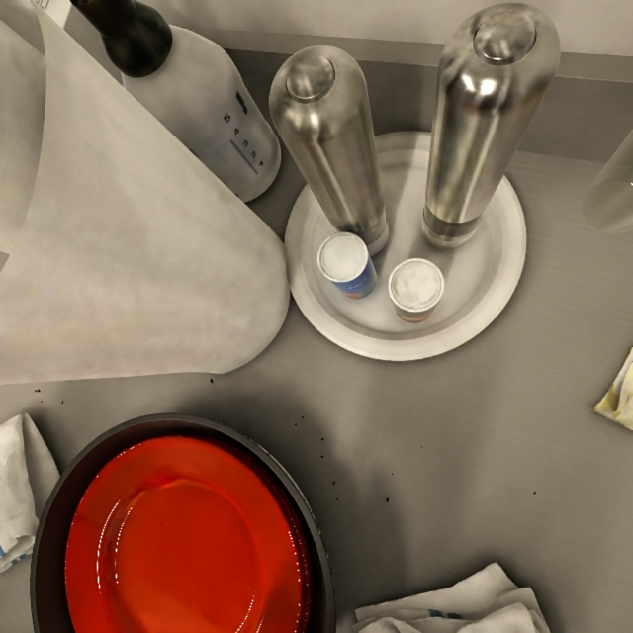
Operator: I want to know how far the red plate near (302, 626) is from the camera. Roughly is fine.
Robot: 32 cm.
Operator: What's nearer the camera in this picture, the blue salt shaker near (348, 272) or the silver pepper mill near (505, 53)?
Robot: The silver pepper mill.
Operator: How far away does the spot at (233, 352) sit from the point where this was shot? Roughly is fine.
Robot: 33 cm.
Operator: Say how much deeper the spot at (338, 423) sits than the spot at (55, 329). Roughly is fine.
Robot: 21 cm.
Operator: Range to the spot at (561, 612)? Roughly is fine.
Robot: 31 cm.
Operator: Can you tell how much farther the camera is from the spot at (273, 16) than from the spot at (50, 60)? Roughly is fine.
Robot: 17 cm.
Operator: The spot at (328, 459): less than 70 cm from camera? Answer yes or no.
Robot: Yes.
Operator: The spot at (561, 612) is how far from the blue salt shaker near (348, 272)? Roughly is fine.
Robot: 34 cm.
